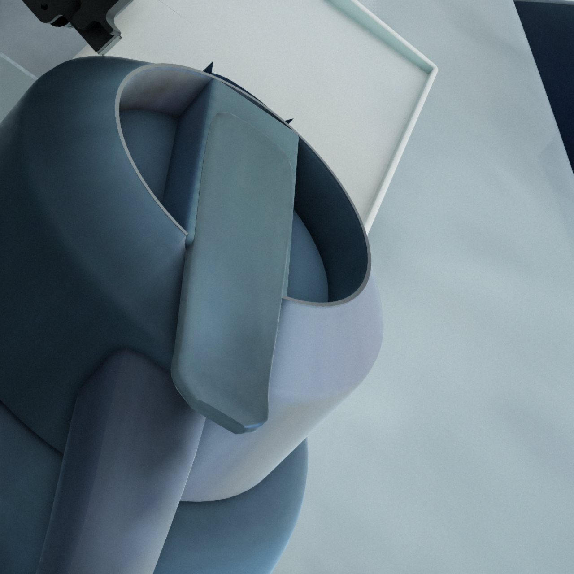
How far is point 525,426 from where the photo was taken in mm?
815

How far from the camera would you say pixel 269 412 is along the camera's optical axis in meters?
0.311

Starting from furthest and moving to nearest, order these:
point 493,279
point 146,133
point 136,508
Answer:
point 493,279 → point 146,133 → point 136,508

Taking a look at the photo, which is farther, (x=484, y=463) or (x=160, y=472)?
(x=484, y=463)

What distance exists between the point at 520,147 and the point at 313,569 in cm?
52.0

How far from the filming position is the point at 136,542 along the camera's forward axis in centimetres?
26.9

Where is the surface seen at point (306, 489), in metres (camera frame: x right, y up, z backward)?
(0.008, -0.087, -0.655)

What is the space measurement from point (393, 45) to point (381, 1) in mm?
277

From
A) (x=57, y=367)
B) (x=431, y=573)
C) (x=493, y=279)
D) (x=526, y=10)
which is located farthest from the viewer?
(x=526, y=10)

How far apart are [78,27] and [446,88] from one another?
590 mm

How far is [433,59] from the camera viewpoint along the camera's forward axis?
1.073 metres

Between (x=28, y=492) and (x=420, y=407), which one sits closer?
(x=28, y=492)

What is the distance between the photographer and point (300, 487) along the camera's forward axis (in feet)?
1.206

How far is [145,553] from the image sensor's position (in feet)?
0.883

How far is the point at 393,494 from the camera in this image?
694 millimetres

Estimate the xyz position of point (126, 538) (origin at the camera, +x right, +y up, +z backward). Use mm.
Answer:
(-28, -44, -268)

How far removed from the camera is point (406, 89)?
79.0cm

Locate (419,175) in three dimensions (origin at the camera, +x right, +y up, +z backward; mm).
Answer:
(81, 69, -934)

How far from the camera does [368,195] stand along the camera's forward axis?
2.235ft

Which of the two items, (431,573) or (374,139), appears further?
(374,139)

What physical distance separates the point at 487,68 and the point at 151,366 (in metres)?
0.873

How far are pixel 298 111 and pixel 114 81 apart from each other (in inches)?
15.12
